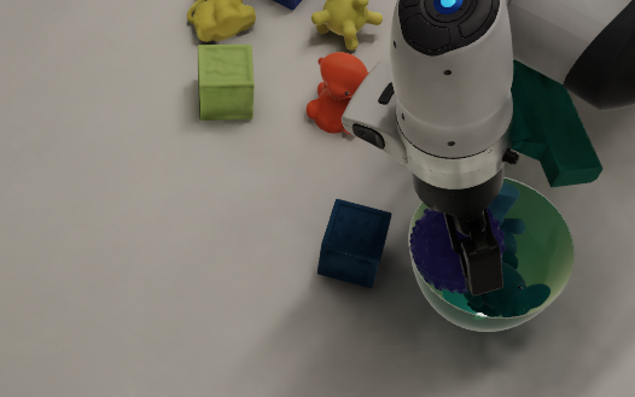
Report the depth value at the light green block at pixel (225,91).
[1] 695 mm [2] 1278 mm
2

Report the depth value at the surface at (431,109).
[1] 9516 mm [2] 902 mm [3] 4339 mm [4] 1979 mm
2

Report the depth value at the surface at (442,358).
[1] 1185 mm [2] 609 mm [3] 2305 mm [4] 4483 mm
1

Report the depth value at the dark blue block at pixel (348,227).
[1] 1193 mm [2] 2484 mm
1

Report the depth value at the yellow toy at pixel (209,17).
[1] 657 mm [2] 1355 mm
2

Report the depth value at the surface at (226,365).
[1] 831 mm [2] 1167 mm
2

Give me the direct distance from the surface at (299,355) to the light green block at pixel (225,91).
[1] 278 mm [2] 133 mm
1

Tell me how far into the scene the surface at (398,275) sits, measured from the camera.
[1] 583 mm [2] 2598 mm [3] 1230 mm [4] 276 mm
3

